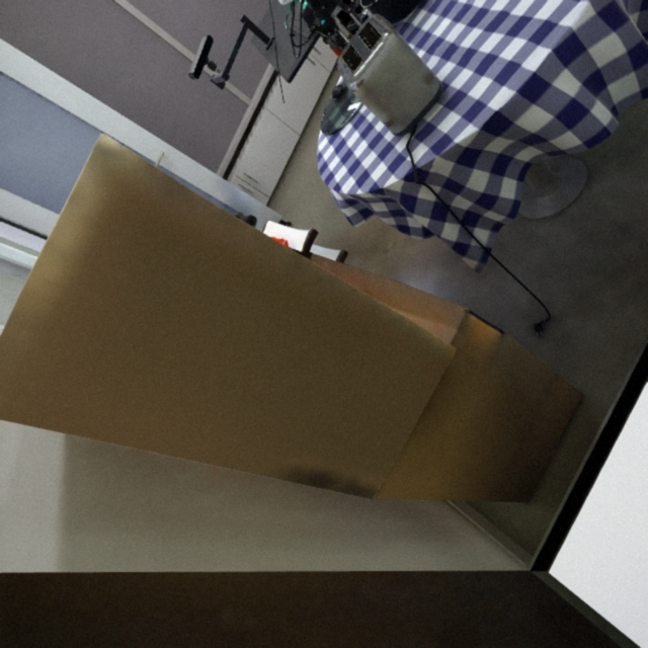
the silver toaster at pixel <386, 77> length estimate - 0.259 m
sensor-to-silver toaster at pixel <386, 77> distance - 0.875 m
